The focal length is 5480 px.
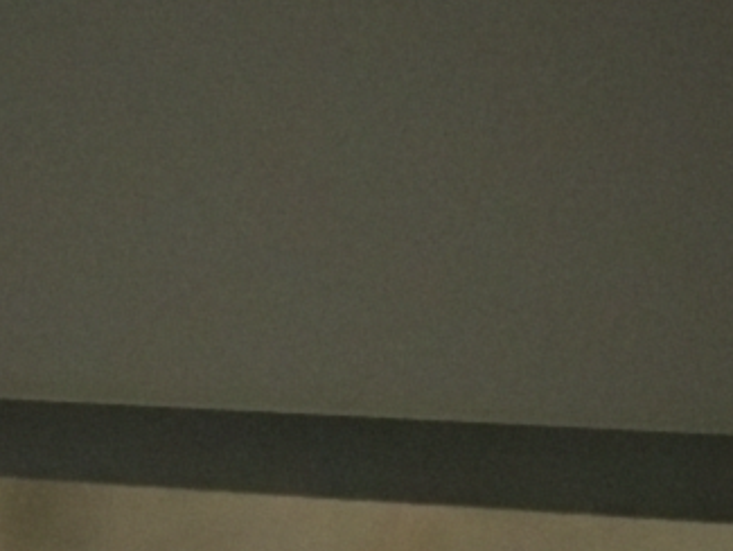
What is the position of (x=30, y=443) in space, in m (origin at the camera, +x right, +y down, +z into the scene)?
(-0.038, 0.019, 0.618)

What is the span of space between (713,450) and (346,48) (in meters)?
0.059

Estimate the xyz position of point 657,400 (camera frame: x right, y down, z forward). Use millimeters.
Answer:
(27, 12, 513)

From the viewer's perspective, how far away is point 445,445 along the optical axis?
1.892 ft

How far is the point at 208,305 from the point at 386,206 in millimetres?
28

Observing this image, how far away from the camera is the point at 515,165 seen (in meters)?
0.518

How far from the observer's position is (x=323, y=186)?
535 millimetres

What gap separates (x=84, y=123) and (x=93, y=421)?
65mm

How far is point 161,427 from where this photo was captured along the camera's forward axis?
604mm

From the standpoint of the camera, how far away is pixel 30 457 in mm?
618

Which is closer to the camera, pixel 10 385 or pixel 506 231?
pixel 506 231

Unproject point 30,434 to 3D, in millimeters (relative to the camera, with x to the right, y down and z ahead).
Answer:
(-38, 18, 617)

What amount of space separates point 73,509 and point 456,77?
2.908 ft

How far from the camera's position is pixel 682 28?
50.1cm

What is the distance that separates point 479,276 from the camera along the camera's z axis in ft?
1.720

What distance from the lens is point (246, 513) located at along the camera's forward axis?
1449mm

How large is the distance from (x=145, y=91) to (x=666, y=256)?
6.5 centimetres

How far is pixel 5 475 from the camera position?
0.622m
